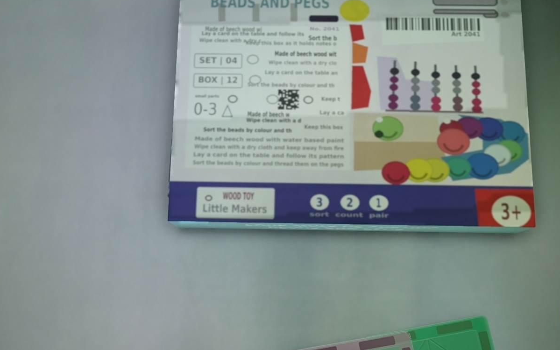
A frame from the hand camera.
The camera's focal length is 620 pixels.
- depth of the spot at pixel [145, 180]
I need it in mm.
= 400
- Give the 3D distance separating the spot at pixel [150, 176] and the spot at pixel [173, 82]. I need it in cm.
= 6.6
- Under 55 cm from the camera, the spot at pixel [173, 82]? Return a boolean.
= True
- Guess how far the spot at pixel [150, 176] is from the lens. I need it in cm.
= 40.0
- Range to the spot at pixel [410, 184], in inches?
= 14.3
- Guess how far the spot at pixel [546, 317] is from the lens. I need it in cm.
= 37.8
